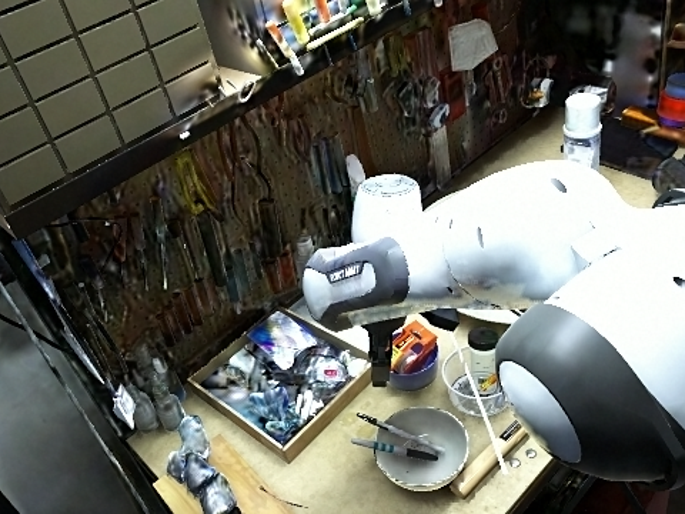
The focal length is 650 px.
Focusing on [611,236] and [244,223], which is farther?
[244,223]

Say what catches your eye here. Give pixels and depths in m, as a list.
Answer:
- plastic packaging [281,401]: 1.070 m
- tray [214,364]: 1.246 m

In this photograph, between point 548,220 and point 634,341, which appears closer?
point 634,341

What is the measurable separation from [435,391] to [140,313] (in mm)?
532

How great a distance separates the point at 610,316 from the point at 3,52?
633 millimetres

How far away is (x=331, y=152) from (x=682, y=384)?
3.206 ft

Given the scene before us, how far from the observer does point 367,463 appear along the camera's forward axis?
3.421 ft

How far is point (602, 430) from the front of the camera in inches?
13.92

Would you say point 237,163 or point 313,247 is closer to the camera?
point 237,163

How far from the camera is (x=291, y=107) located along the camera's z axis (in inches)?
48.11

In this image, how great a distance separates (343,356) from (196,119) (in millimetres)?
556

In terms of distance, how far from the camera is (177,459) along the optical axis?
1.068 meters

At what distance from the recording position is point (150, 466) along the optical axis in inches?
43.78

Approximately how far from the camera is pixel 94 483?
3.993ft

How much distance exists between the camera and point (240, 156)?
1155 millimetres

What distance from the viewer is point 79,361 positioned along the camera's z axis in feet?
3.431

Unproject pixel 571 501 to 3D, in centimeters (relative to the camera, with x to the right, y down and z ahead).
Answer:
(38.1, 40.9, 111.8)

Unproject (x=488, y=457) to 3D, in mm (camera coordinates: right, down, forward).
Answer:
(217, 298, 989)
